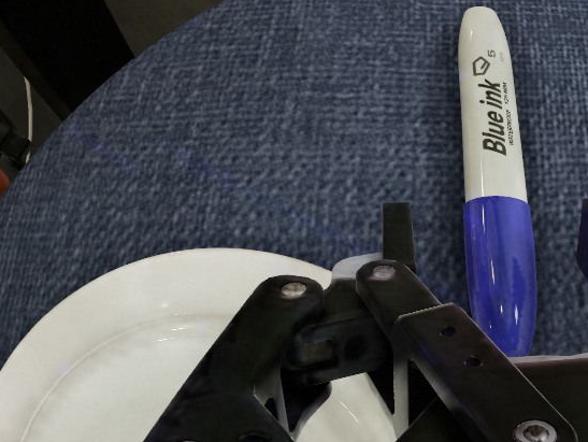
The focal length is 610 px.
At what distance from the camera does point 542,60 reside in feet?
0.73

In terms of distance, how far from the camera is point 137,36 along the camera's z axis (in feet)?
3.89

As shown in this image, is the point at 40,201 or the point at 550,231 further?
the point at 40,201

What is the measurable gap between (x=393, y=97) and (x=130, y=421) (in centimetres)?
14.7

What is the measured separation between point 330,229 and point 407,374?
0.11 metres

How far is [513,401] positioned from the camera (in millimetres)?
80

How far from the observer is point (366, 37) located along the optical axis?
0.24 m

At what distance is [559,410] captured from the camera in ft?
0.28

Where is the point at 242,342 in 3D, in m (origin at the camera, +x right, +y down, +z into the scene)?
(-0.009, 0.021, 0.107)

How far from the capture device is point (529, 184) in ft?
0.67

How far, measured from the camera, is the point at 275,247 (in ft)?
0.69

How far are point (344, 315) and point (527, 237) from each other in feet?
0.28

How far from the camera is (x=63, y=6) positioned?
413 mm

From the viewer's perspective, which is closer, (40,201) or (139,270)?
(139,270)

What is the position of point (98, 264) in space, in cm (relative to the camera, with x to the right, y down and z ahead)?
(-7.2, 1.6, 21.7)

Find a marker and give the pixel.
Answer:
(484, 50)

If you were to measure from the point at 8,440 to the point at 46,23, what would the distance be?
0.31m
